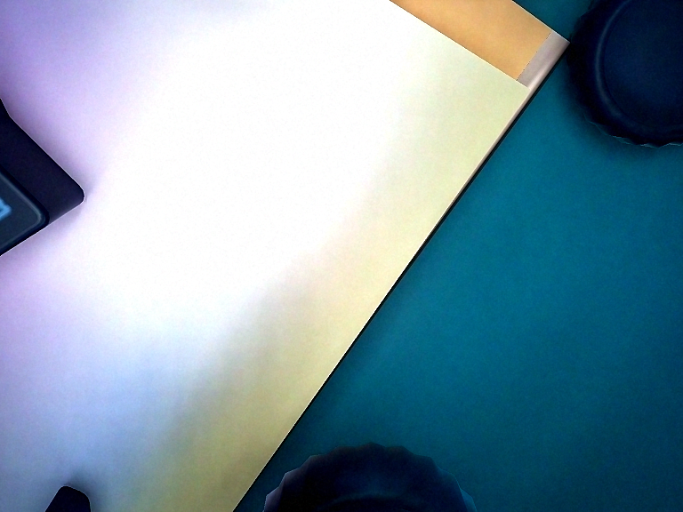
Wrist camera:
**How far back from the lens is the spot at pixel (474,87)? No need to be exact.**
14 centimetres

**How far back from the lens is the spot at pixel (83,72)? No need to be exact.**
14 centimetres

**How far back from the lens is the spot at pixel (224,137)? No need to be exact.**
15 centimetres

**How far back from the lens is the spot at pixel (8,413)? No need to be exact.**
16 centimetres

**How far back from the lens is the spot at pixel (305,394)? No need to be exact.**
16 centimetres

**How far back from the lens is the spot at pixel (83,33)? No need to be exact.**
14 centimetres

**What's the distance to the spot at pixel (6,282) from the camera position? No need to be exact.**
15 centimetres

